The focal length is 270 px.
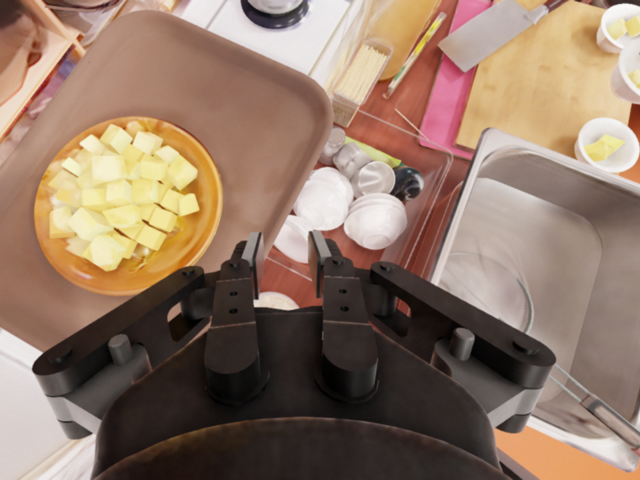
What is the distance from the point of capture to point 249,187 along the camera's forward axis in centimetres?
30.9

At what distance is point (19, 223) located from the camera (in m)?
0.26

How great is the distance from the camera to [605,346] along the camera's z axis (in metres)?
0.41

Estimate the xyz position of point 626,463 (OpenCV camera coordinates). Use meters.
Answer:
(0.316, 0.236, 0.342)

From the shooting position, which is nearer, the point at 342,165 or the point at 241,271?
the point at 241,271

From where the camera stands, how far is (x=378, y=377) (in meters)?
0.07

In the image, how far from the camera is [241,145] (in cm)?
31.7

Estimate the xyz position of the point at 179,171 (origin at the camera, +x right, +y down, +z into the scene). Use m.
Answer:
(-0.148, -0.072, 0.264)

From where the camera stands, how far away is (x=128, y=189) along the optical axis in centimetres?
25.2

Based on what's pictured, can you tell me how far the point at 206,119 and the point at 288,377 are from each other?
33.7 centimetres

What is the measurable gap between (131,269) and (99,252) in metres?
0.03

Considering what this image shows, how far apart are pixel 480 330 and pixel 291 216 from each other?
0.35 m

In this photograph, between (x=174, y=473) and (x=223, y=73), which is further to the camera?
(x=223, y=73)

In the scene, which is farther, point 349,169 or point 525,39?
point 525,39

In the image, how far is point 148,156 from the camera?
273mm

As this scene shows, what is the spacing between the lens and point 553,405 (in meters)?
0.40

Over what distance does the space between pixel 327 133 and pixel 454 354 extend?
28.6cm
